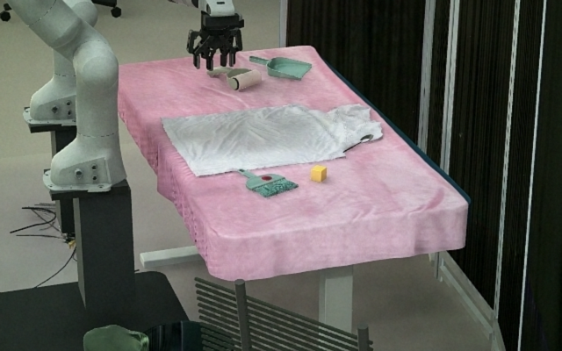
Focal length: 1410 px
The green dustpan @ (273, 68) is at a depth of 4.7 m.
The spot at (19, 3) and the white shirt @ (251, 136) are 0.9 m apart.
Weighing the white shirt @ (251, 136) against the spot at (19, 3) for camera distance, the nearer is the spot at (19, 3).
